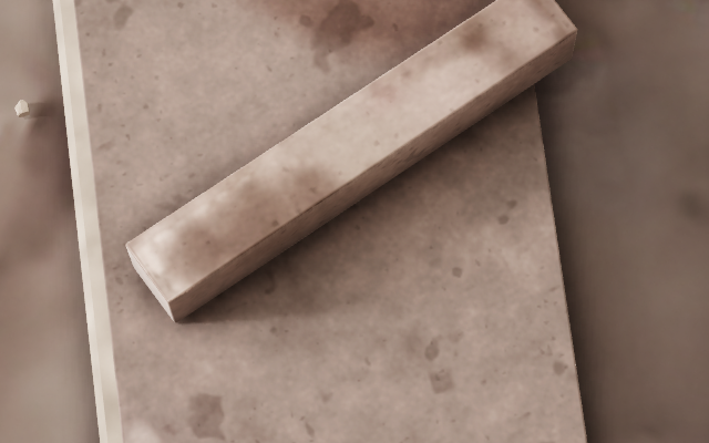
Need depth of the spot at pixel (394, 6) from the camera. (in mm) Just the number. 458
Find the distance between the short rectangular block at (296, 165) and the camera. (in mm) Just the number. 429
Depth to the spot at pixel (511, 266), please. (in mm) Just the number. 438
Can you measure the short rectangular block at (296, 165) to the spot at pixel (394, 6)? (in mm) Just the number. 52
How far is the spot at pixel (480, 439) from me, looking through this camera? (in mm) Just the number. 425
